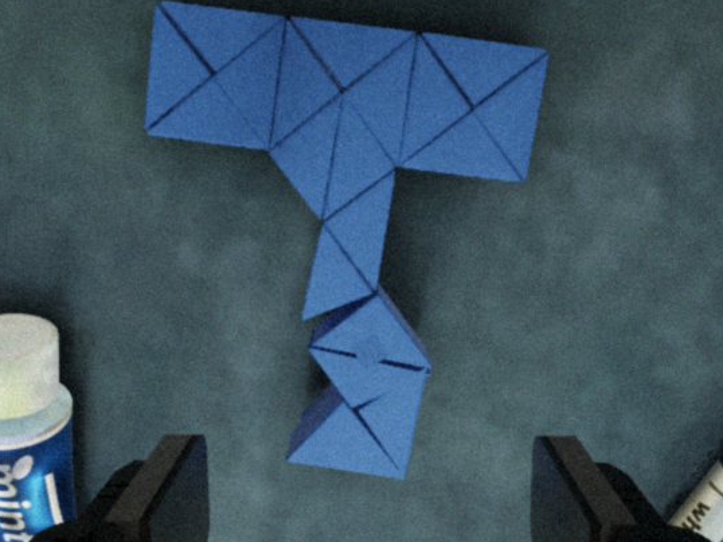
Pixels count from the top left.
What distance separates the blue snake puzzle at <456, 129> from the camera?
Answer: 0.209 metres
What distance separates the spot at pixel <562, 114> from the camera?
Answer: 0.236 metres
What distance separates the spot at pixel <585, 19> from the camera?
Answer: 0.226 metres
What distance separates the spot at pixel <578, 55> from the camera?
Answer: 0.230 metres
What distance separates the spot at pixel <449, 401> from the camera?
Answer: 0.273 metres
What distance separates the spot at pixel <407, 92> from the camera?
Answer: 0.208 metres
